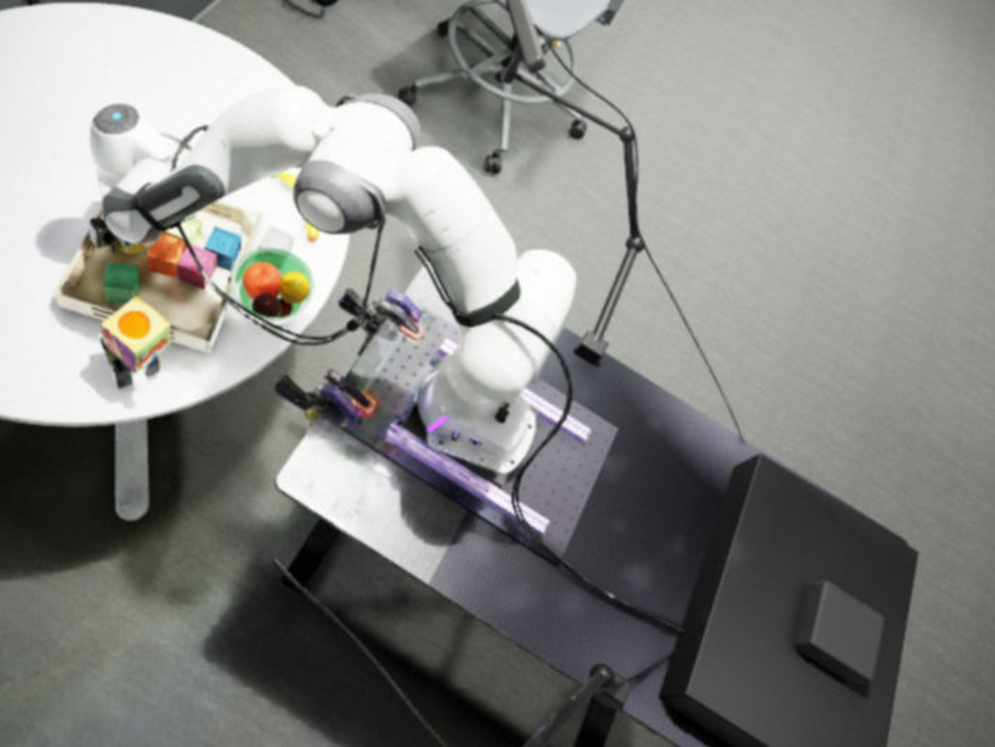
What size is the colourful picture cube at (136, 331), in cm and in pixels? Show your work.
Physical size ≈ 10.7 cm
Opposite edges: (114, 354), (157, 311)
Size in the image = √((157 − 114)² + (354 − 311)²) = 61 px
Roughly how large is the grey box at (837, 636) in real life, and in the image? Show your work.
Physical size ≈ 12.7 cm
Opposite edges: (821, 663), (860, 601)
Size in the image = √((860 − 821)² + (663 − 601)²) = 73 px
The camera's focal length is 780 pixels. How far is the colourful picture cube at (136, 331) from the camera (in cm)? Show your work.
Depth = focal length × physical size / size in the image = 780 × 10.7 / 61 = 136.8 cm
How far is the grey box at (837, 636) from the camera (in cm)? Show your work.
Depth = focal length × physical size / size in the image = 780 × 12.7 / 73 = 135.7 cm
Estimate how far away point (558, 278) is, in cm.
112.5
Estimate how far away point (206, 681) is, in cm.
184.5
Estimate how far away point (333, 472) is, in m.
1.357
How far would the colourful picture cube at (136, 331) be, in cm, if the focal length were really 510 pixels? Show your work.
Depth = focal length × physical size / size in the image = 510 × 10.7 / 61 = 89.5 cm
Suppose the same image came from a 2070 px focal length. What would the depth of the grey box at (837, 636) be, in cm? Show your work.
Depth = focal length × physical size / size in the image = 2070 × 12.7 / 73 = 360.1 cm
